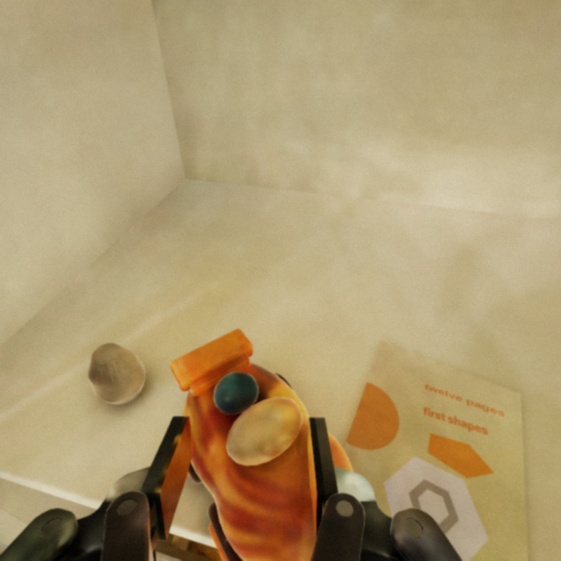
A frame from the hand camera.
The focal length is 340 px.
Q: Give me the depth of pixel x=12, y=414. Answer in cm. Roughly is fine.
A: about 23 centimeters
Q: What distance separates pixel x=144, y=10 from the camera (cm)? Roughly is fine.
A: about 37 centimeters
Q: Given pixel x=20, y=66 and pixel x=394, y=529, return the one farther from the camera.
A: pixel x=20, y=66
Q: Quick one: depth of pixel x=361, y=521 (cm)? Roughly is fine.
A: about 10 centimeters
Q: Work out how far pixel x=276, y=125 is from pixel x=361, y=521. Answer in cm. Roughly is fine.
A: about 43 centimeters
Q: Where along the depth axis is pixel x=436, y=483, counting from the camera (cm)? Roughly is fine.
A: about 19 centimeters
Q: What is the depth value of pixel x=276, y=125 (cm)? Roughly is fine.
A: about 43 centimeters
